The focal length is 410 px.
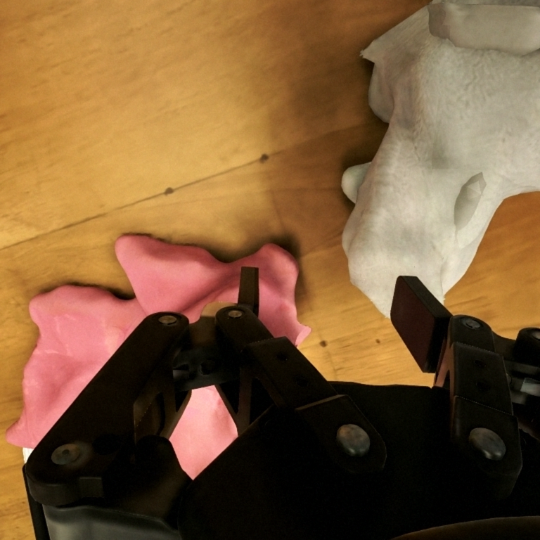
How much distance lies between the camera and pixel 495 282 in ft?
1.008

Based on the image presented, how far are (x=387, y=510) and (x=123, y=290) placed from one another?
0.272 m

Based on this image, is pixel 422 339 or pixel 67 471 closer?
pixel 67 471

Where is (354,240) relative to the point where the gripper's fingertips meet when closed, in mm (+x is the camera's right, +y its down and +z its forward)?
(21, -23, 40)

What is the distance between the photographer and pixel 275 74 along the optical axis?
0.816 feet

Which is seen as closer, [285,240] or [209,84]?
[209,84]

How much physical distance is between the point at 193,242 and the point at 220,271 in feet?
0.141

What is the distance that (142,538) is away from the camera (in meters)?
0.070

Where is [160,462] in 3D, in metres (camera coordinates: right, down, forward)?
(-0.021, 0.037, 0.078)

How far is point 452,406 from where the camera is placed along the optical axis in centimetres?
8.5

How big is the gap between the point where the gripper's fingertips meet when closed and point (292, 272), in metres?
0.093

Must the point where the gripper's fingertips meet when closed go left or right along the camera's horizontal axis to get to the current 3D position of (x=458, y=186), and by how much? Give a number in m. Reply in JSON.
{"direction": "right", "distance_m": 0.070}

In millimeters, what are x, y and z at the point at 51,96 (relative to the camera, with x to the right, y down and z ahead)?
(-135, -107, 252)

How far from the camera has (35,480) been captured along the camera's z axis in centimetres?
6.7

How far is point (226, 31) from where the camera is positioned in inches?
9.42

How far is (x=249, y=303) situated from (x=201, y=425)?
0.207m

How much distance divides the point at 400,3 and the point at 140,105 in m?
0.165

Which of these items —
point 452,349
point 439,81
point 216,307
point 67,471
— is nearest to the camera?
point 67,471

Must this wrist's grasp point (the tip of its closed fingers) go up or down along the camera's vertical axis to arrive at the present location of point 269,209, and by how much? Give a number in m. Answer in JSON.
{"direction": "up", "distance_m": 0.050}

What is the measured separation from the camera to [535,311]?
12.51 inches

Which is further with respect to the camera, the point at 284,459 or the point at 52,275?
the point at 52,275

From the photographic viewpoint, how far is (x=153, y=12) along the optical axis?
0.770 ft

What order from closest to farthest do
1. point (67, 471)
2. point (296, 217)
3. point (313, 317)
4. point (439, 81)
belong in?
point (67, 471) → point (439, 81) → point (296, 217) → point (313, 317)

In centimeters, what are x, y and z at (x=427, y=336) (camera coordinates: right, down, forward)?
(5.3, 2.3, 13.8)

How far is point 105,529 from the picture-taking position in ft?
0.229

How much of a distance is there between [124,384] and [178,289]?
0.564 ft

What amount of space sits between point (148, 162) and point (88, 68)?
0.063 metres
